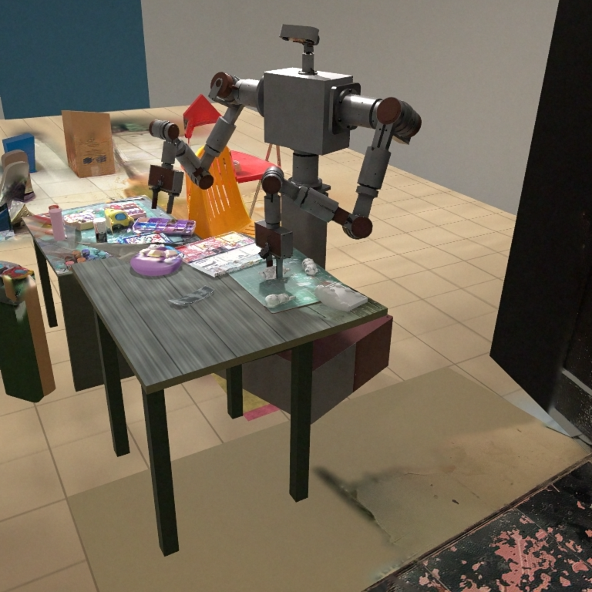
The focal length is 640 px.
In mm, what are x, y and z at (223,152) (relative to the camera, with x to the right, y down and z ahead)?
(-381, -759, 3365)

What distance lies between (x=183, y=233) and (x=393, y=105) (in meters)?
1.166

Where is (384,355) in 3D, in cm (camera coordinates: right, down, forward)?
(39.5, 26.7, 285.3)

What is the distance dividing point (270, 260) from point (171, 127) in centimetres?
72.1

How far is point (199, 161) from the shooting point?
8.590 feet

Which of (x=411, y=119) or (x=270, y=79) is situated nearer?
(x=411, y=119)

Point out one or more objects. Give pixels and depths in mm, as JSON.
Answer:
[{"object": "grey curved strip", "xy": [192, 298], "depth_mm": 1985}, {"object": "yellow rounded block", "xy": [116, 223], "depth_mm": 2830}, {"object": "white plaster tray", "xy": [349, 301], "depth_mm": 1967}, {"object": "folding paint palette", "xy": [232, 254], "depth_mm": 2280}]

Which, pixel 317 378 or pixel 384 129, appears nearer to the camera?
pixel 384 129

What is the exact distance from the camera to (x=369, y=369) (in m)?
2.782

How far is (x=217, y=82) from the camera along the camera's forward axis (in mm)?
2522

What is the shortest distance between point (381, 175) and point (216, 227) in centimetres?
139.7

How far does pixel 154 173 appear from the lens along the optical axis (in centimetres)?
249.3

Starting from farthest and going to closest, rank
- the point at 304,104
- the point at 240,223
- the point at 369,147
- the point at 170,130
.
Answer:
the point at 240,223
the point at 170,130
the point at 304,104
the point at 369,147

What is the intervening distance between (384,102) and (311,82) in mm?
292

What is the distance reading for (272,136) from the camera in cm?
241.1

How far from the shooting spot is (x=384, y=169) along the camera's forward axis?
207.4cm

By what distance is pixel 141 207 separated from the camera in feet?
10.421

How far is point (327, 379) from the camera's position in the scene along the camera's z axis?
2.520m
